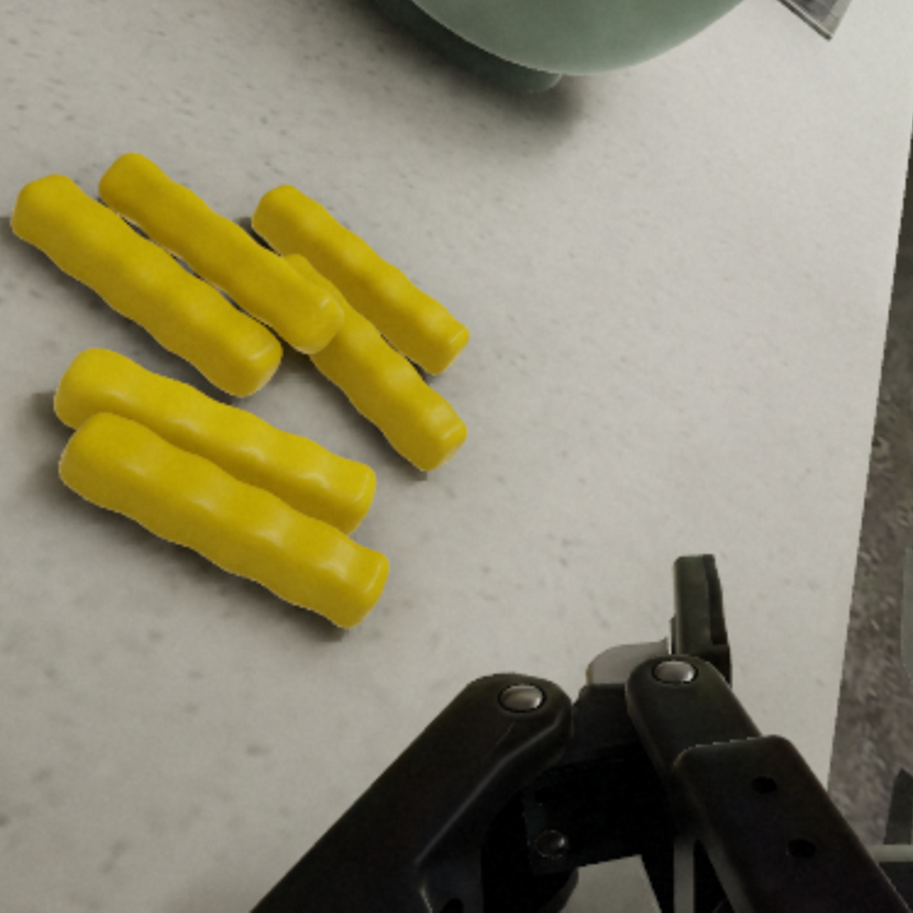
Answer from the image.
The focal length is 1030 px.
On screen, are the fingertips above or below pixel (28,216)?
In the picture, the fingertips are below pixel (28,216).
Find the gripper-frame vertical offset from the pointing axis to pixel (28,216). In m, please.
Move the gripper 0.06 m up.
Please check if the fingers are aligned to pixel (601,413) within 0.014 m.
No.
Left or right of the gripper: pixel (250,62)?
Looks like left.
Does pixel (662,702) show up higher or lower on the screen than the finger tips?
Pixel (662,702) is lower in the image.
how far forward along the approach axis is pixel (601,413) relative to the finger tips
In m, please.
I'd say 0.09 m.
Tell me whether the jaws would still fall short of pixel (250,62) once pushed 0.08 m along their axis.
Yes.
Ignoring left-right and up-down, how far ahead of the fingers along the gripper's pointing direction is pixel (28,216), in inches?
Approximately 1 in.
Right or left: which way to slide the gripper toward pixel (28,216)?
Left, judging by the image.
